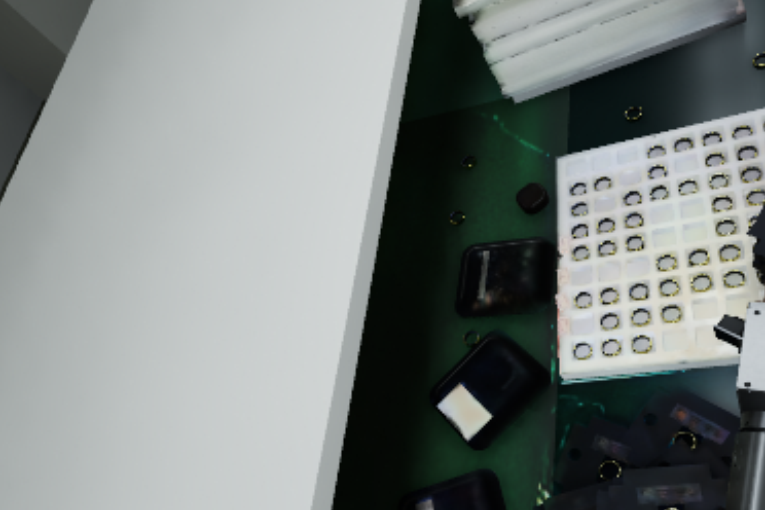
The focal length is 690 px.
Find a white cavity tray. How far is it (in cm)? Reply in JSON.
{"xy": [620, 270], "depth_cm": 88.0}
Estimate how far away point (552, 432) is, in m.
0.848
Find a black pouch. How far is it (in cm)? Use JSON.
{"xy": [513, 377], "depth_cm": 87.3}
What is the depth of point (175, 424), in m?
0.460
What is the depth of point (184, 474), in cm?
43.7
